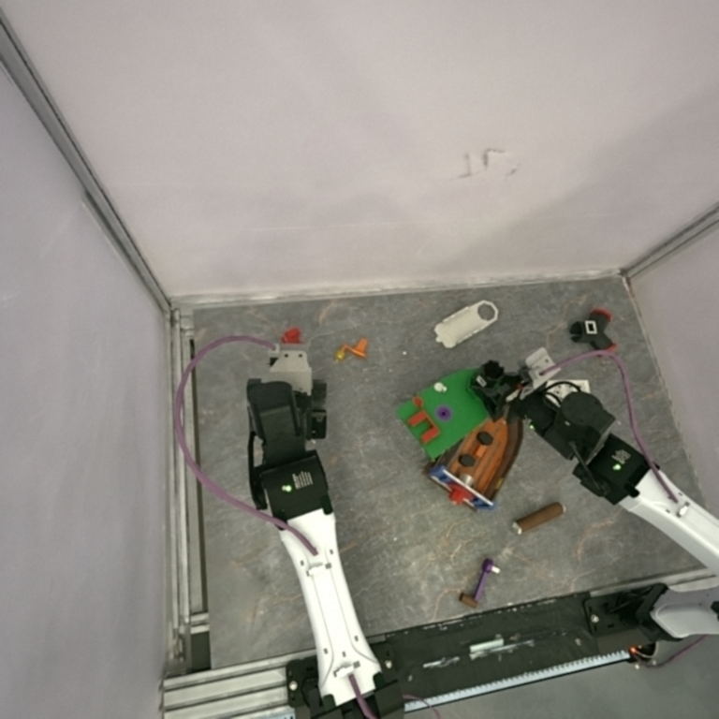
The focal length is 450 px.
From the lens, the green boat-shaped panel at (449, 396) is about 87 cm away.
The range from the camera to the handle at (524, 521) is 95 cm.
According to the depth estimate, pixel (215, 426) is 94 cm from the camera.
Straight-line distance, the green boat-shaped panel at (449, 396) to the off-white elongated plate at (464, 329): 28 cm.
